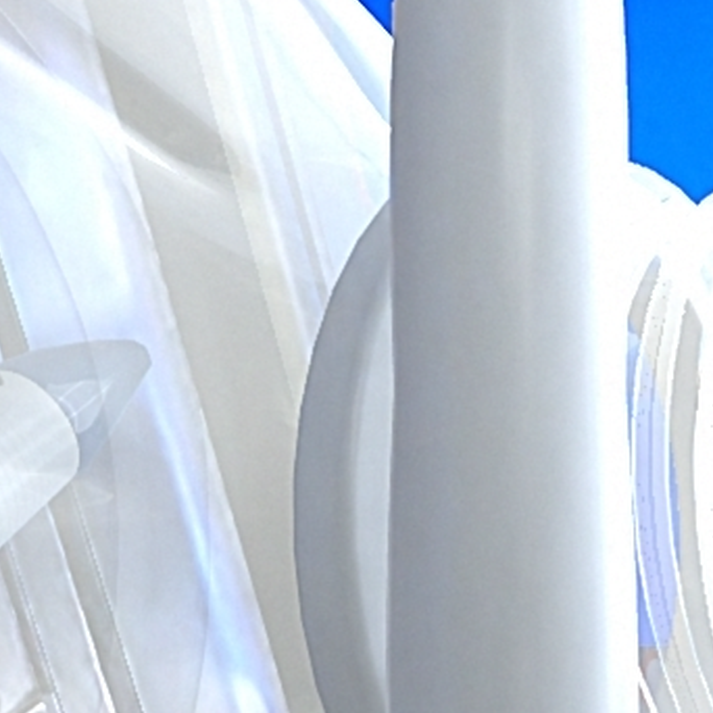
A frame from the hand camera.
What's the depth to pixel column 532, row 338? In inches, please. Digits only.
2.4
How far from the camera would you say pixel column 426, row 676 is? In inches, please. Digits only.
2.4
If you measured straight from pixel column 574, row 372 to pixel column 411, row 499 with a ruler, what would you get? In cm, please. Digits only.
0.7
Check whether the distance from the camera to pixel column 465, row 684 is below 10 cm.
Yes
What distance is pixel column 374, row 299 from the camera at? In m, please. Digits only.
0.118
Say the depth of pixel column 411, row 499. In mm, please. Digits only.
62
